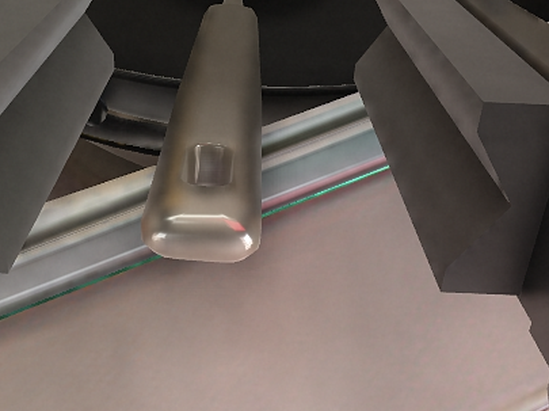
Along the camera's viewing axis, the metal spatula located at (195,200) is 4.4 inches out.
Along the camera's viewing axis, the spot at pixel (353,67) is 12.3 inches out.
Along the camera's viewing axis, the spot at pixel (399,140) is 3.5 inches out.
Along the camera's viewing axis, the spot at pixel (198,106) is 5.8 inches out.
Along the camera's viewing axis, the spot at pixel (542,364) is 5.2 inches out.
